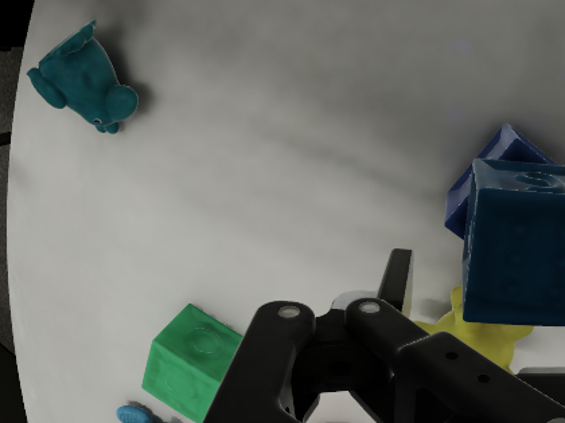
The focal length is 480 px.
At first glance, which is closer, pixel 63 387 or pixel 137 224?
pixel 137 224

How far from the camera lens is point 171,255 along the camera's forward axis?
13.60 inches

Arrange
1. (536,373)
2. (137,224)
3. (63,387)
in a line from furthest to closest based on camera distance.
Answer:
(63,387), (137,224), (536,373)

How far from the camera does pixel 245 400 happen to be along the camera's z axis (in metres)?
0.083

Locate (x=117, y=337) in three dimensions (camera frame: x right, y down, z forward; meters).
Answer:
(-0.149, 0.110, 0.400)

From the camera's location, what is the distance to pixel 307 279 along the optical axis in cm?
31.1

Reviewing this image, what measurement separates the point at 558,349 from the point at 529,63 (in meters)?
0.189

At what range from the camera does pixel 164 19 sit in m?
0.290

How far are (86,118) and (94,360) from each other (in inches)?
9.40

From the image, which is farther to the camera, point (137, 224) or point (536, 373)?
point (137, 224)

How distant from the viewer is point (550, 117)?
0.740 feet

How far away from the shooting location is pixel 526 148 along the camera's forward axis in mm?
188

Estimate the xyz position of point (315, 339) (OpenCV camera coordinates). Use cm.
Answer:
(0.7, 3.0, 11.0)

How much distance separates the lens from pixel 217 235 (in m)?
0.325

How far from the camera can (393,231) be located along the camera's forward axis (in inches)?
11.01

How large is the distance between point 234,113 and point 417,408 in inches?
9.16

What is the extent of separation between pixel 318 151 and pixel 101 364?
305 millimetres
